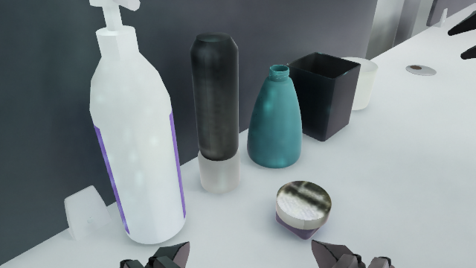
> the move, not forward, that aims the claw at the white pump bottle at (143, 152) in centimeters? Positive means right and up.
-9.3, 6.5
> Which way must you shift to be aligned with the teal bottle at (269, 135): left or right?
right
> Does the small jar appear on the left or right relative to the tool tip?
right
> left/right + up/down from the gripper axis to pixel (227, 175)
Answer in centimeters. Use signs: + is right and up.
-2.3, 3.3
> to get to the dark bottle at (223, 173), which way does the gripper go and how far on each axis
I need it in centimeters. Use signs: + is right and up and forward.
-2.8, 3.6, 16.8
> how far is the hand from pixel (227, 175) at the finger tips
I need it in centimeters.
17.8
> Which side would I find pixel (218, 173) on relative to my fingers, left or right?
left
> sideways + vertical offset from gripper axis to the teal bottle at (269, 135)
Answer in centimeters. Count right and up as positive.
3.3, 8.4
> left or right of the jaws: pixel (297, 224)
right
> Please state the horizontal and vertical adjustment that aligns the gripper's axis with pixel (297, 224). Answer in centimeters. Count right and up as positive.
5.5, -1.4
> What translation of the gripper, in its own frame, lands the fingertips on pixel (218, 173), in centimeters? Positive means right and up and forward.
-3.5, 3.5, 16.8
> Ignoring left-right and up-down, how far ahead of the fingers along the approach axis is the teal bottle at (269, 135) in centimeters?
20.1
